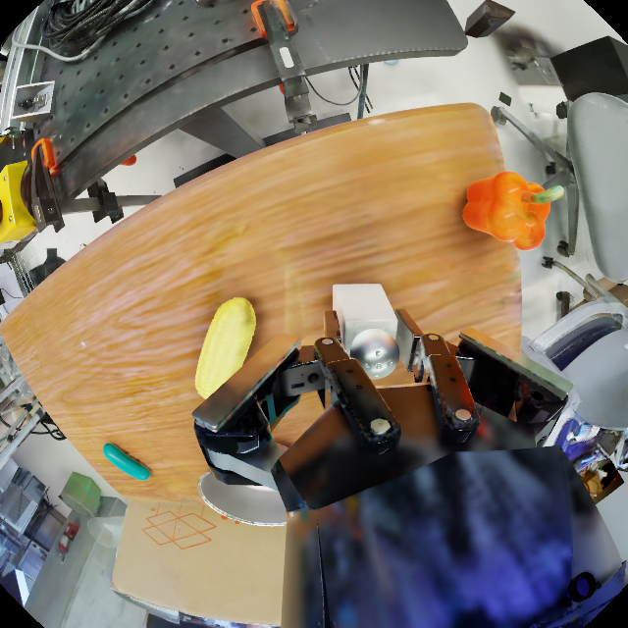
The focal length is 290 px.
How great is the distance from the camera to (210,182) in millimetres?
170

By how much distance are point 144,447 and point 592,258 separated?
177.6cm

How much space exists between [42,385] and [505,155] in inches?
54.75

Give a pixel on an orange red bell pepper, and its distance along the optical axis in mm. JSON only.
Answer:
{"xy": [517, 223], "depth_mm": 124}

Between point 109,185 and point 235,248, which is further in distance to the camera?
point 109,185

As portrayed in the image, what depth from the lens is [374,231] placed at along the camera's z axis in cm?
18.4

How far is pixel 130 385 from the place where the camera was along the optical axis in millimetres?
237

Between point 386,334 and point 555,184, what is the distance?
3.602ft

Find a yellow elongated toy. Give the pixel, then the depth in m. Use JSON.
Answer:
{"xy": [213, 366], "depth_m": 0.189}

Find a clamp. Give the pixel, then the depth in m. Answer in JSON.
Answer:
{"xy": [270, 21], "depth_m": 0.126}

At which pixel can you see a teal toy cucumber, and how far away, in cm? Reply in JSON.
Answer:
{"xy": [119, 457], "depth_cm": 26.5}

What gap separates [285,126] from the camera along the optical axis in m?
0.780

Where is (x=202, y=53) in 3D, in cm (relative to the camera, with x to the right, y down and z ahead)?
(-9.3, -21.8, 15.5)

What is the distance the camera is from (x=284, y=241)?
7.37 inches

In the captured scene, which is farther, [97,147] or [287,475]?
[97,147]

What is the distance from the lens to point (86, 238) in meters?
0.899

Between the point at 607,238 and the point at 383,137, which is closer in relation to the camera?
the point at 383,137

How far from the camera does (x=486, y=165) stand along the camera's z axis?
0.162 m

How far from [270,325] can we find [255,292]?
0.027 metres

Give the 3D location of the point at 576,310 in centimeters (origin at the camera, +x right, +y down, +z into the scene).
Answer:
(69.5, -0.9, 52.8)

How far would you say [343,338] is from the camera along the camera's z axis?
15.4 centimetres
